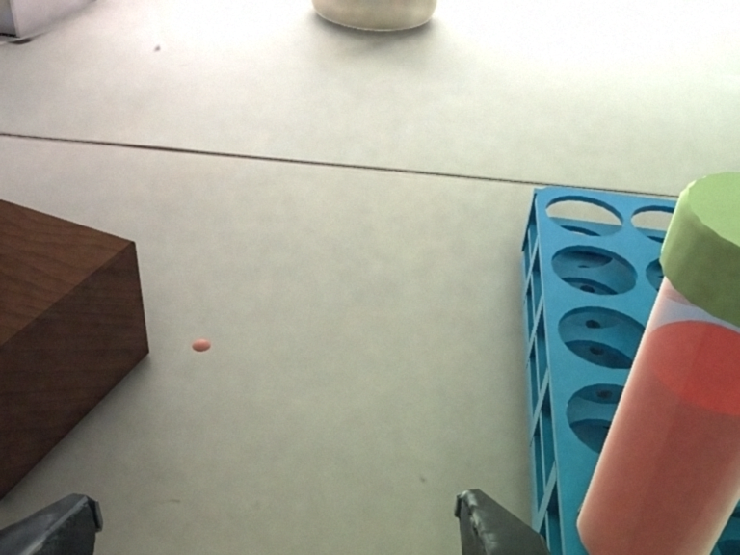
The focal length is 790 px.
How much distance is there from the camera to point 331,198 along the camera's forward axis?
360 mm

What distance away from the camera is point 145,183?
14.16 inches

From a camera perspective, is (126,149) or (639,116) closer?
(126,149)

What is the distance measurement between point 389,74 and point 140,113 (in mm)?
155

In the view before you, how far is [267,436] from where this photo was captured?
0.242 m

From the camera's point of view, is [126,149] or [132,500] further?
[126,149]

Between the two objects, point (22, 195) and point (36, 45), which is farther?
point (36, 45)

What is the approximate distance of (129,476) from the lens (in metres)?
0.226

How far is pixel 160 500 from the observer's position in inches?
8.67

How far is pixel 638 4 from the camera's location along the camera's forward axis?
0.646 metres

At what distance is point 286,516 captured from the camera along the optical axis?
0.717 feet

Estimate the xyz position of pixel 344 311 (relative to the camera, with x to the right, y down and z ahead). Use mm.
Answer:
(-10, 13, 294)

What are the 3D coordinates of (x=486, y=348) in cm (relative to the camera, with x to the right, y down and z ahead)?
(4.2, 2.5, 28.3)

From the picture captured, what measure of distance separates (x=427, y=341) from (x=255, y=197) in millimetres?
119

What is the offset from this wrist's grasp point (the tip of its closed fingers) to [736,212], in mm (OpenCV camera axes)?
(74, -45, 14)

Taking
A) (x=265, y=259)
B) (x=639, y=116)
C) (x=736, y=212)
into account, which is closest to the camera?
(x=736, y=212)

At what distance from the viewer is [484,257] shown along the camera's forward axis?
330 mm

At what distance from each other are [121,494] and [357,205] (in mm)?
177

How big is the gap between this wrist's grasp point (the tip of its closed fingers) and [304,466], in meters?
0.118

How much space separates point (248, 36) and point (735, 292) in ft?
1.485

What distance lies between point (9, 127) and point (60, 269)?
205mm

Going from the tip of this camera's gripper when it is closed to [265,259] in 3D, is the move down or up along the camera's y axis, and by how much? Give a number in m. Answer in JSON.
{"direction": "up", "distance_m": 0.041}

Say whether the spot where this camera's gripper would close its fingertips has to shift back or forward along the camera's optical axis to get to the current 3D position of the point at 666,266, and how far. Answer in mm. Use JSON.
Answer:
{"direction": "forward", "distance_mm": 20}

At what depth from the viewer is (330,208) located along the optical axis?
13.89 inches

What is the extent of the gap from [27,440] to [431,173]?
0.230 meters

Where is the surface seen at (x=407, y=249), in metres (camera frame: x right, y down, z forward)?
(0.016, -0.012, 0.331)

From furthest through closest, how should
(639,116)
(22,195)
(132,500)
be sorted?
(639,116)
(22,195)
(132,500)
